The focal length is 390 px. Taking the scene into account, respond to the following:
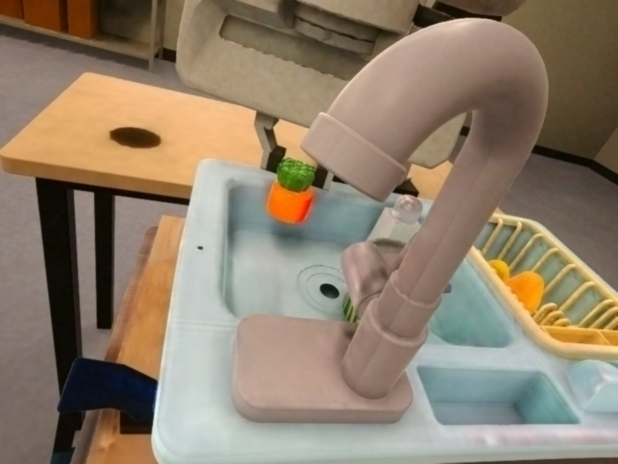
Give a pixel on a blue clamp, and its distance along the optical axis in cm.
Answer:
[108, 385], 20.3 cm

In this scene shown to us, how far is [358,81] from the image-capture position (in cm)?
7.3

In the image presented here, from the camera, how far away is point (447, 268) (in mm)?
140

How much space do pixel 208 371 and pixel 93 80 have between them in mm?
734

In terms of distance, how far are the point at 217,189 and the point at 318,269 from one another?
116 mm

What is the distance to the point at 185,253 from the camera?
242 mm

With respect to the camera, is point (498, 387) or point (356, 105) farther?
point (498, 387)

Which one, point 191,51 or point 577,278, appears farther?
point 577,278

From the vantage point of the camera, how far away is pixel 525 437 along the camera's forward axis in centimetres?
19.9

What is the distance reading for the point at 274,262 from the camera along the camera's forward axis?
1.141ft

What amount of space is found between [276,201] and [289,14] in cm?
13.1

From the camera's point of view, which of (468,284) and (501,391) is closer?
(501,391)

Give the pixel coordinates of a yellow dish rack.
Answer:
(558, 329)

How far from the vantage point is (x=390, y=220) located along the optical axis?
363 mm

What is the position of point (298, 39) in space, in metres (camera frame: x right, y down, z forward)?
(-0.007, -0.123, 0.247)

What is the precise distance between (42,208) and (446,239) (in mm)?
582

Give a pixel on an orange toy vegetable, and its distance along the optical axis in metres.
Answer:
[293,203], 0.305 metres

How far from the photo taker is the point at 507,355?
247 mm

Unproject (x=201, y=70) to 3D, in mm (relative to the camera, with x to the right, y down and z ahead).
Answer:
(-74, -110, 266)

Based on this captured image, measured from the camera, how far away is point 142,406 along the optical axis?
0.217 metres
